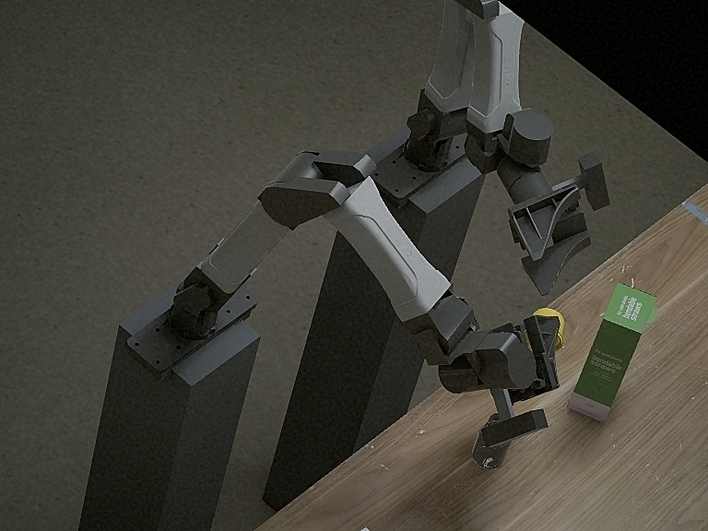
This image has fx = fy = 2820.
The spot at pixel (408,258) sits 3.56 m from the camera.
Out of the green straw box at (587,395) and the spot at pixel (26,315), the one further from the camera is the spot at pixel (26,315).
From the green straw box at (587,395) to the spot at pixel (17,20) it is 1.95 m.
